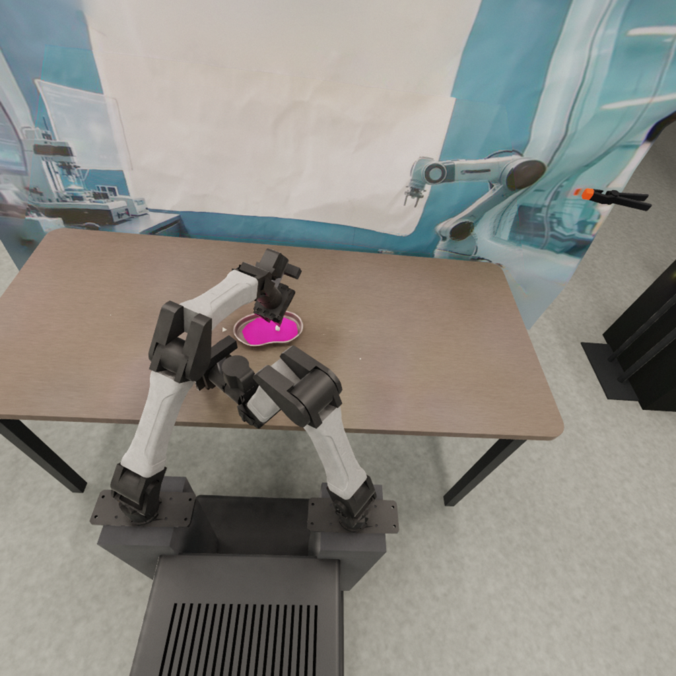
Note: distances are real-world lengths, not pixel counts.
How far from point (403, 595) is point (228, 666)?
854 millimetres

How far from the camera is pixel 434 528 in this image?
5.222ft

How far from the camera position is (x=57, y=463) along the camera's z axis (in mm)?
1353

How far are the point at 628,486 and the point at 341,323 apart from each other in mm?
1578

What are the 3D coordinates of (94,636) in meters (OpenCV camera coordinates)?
(-0.775, 0.947, 1.274)

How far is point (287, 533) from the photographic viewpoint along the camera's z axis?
1393mm

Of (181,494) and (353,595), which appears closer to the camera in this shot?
(181,494)

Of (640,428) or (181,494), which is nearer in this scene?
(181,494)

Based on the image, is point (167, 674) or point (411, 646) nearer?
point (167, 674)

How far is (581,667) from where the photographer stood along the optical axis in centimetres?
136.2

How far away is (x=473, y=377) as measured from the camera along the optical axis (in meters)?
1.154

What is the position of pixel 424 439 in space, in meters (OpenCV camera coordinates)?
(0.396, 0.465, 1.829)

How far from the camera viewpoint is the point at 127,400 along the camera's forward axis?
0.993m

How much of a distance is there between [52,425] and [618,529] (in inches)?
94.63

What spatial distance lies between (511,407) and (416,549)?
0.775m

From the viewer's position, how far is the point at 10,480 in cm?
153.1

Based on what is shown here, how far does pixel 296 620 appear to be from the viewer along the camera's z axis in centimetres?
82.5

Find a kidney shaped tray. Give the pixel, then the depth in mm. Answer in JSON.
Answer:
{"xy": [236, 327], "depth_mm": 1160}
